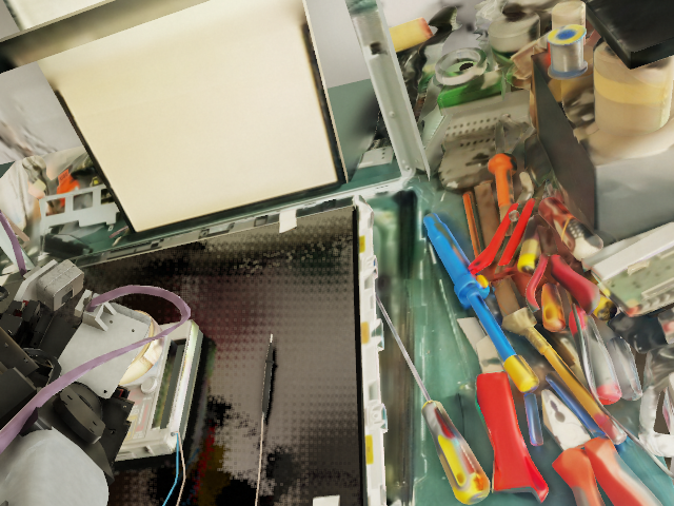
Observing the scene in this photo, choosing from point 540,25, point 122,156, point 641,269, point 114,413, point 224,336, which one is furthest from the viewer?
point 122,156

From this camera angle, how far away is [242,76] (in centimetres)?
88.6

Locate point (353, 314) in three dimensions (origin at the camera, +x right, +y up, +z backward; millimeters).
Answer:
(19, -73, -651)

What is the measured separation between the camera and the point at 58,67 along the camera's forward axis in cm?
91.4

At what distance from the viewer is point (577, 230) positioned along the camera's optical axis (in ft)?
2.12

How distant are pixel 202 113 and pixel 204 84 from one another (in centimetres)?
4.8

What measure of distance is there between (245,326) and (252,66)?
43.2 centimetres

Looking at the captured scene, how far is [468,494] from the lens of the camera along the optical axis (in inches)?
20.18

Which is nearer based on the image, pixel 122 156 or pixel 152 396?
pixel 152 396

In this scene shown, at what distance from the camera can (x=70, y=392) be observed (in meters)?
0.34

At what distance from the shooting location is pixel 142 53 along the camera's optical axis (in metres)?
0.89

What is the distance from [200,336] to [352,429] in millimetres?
247

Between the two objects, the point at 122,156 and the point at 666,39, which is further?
the point at 122,156

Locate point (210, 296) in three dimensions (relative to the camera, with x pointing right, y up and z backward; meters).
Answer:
(-0.174, -0.060, -0.749)

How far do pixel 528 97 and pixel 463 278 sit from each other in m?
0.38

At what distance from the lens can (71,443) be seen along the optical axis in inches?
11.15

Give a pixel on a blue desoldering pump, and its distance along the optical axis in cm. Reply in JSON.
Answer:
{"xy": [455, 258], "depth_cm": 72.2}

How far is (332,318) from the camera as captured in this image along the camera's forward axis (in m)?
0.66
